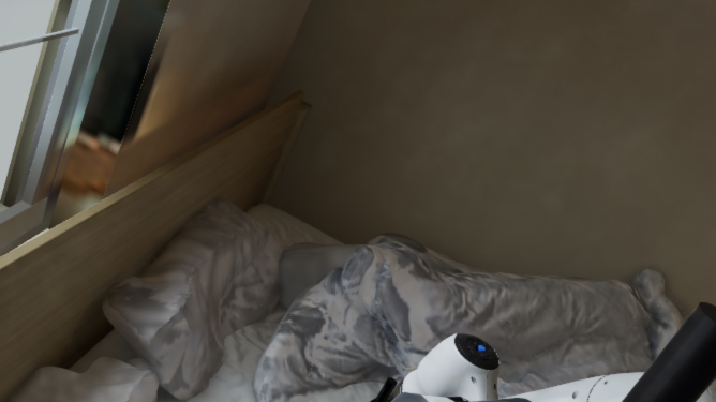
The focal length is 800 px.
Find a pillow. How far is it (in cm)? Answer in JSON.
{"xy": [232, 249], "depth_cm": 173.2}
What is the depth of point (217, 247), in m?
1.661
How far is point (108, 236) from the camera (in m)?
1.355
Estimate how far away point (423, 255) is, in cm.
213.1
